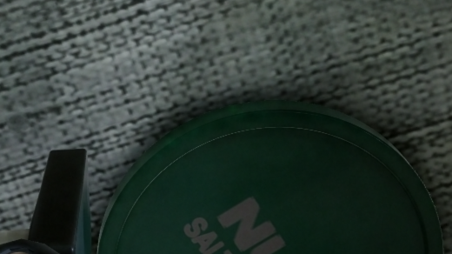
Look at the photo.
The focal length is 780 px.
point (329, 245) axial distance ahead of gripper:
1.5cm
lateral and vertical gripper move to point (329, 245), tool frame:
1.6cm to the right, 3.0cm down
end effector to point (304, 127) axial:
1.4cm
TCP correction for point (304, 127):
0.8cm to the right, 0.1cm up
